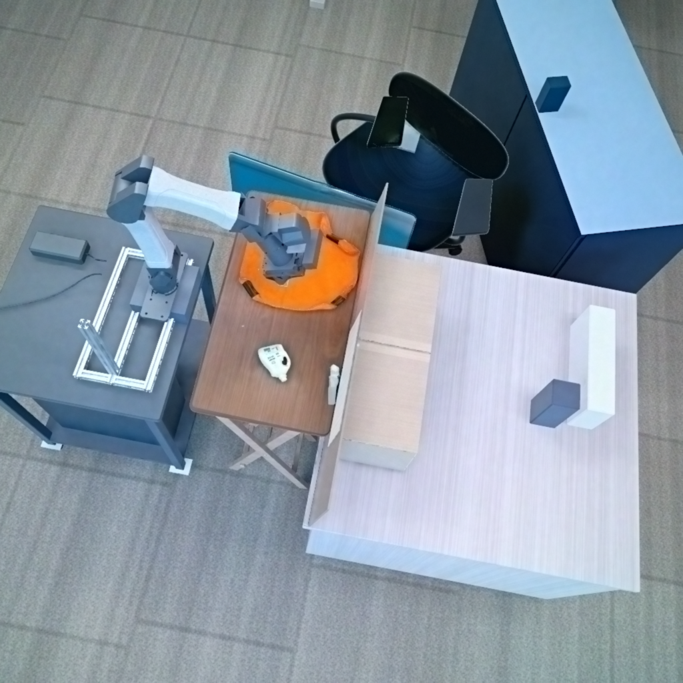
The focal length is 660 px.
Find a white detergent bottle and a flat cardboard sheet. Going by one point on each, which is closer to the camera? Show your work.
White detergent bottle: pixel (275, 365), depth ≈ 158.0 cm
Flat cardboard sheet: pixel (327, 488), depth ≈ 139.1 cm
Depths: 139.1 < 158.0
Answer: flat cardboard sheet
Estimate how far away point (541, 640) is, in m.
2.12
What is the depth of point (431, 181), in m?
2.13
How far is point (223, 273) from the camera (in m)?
2.56
